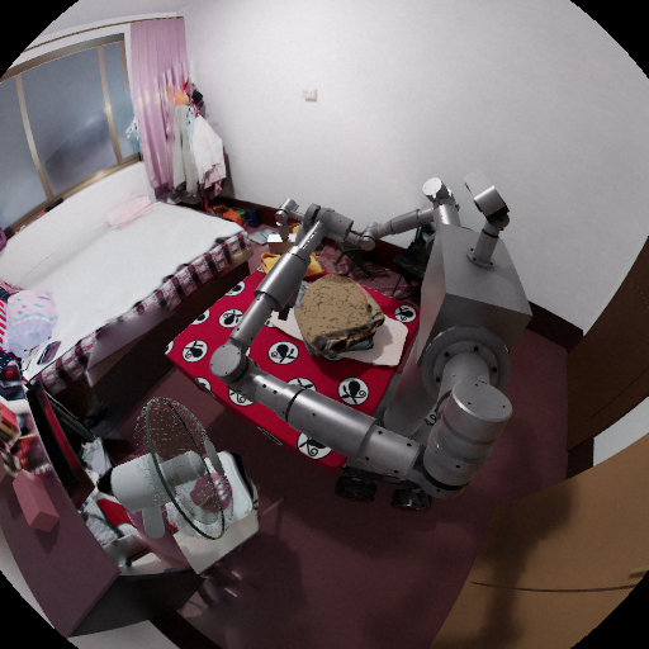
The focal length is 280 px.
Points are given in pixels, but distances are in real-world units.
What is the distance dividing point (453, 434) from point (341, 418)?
0.151 metres

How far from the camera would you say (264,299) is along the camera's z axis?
1.506 ft

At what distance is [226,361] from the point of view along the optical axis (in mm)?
418

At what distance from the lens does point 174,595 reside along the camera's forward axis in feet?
1.938

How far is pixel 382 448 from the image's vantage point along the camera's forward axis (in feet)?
1.080

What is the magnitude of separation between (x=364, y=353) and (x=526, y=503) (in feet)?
3.160

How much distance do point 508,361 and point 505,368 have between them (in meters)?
0.013

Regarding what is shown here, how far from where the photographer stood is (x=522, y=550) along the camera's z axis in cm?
59.4

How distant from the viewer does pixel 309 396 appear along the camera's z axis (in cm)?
39.2

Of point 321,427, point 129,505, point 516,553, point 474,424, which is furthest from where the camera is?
point 516,553

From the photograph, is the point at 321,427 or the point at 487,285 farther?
the point at 487,285

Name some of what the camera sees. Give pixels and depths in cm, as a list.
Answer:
- spotted pastel pillow [23,313]: 111.0 cm
- pale pink cloth [385,350]: 104.4 cm
- folded patterned clothing [326,304]: 107.8 cm
- dark green folding stool [341,246]: 205.9 cm
- electric fan [197,486]: 47.1 cm

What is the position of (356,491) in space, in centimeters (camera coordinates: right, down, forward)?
(13.8, 71.1, 104.6)

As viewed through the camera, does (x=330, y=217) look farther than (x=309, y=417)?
Yes

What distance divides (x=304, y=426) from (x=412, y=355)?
19.22 inches

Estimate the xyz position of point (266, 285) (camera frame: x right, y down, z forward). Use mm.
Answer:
(-97, -65, 463)

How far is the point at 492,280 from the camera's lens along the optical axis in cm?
47.6

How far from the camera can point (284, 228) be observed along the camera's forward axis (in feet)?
3.613
